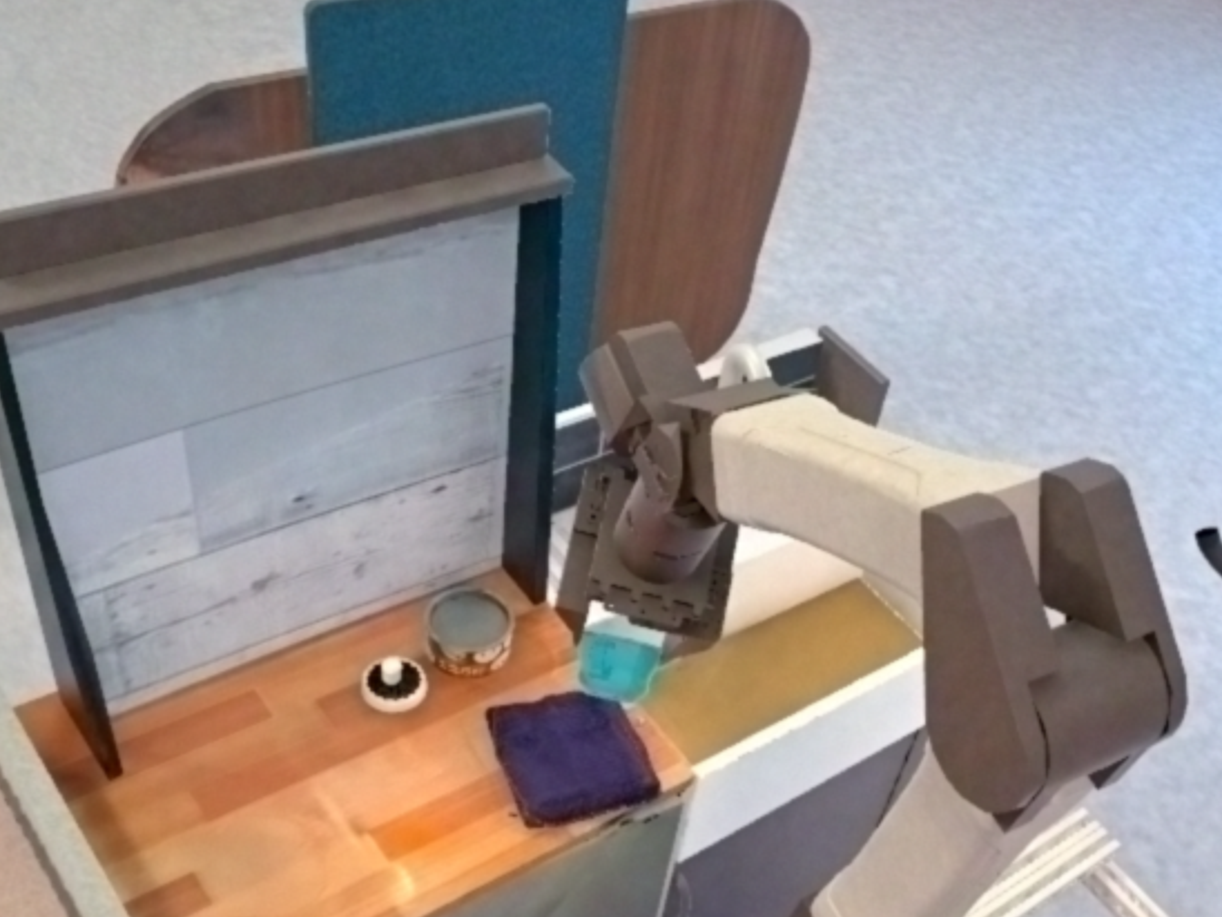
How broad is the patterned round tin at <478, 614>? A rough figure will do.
6 cm
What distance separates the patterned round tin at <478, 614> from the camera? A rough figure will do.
106 cm
